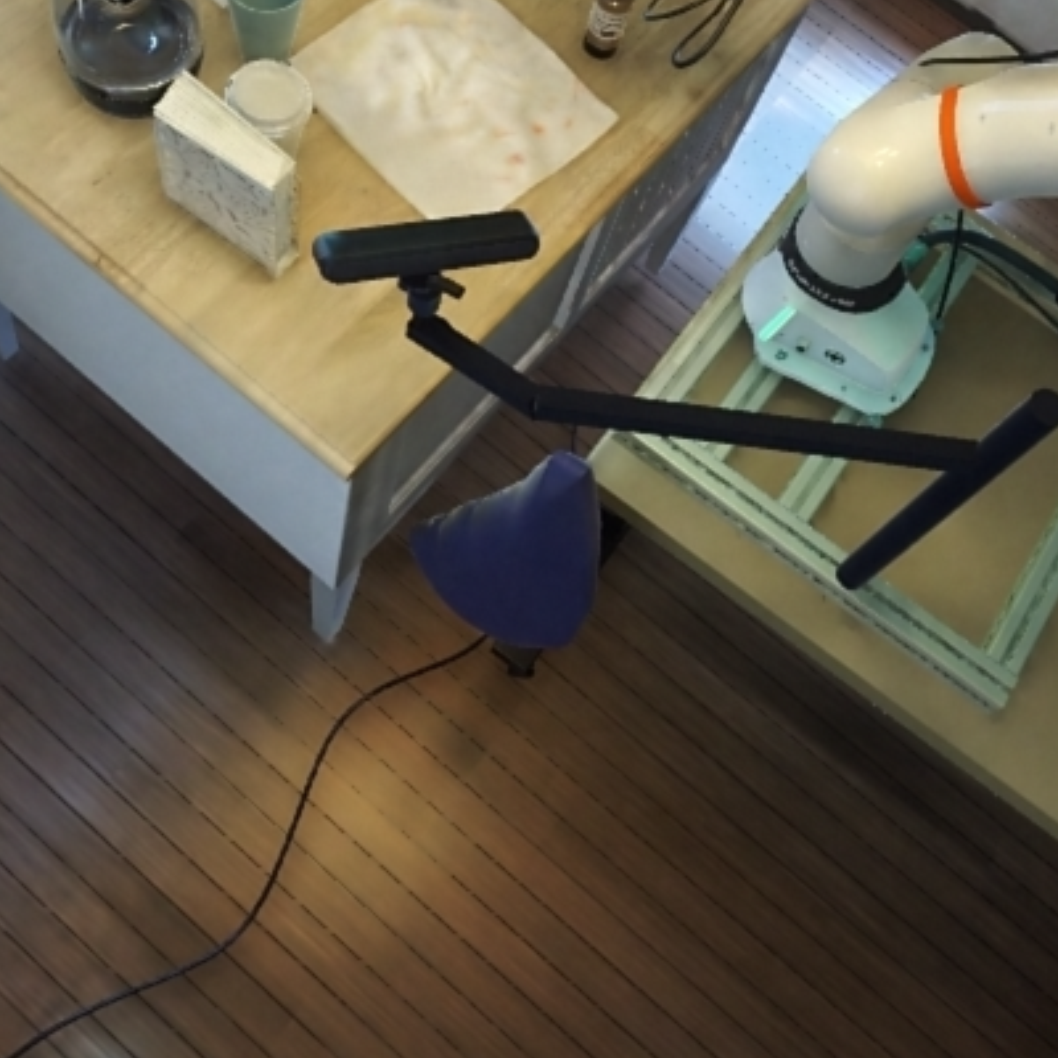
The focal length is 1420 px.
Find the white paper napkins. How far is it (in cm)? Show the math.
Location: (260, 157)
Opposite edges: (174, 80), (290, 216)
Apparent size = √((290 − 174)² + (216 − 80)²) = 179 px
Physical size ≈ 17.2 cm
Depth = focal length × physical size / apparent size = 1420 × 17.2 / 179 = 136.4 cm
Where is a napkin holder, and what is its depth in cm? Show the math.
Location: (215, 202)
Opposite edges: (153, 130), (301, 237)
Apparent size = √((301 − 153)² + (237 − 130)²) = 183 px
Physical size ≈ 18.2 cm
Depth = focal length × physical size / apparent size = 1420 × 18.2 / 183 = 141.2 cm
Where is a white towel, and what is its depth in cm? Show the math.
Location: (416, 88)
Opposite edges: (362, 8), (536, 182)
Apparent size = √((536 − 362)² + (182 − 8)²) = 246 px
Physical size ≈ 30.0 cm
Depth = focal length × physical size / apparent size = 1420 × 30.0 / 246 = 173.2 cm
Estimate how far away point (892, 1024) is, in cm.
213.9
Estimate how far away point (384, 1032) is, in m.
2.017
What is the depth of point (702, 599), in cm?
238.4
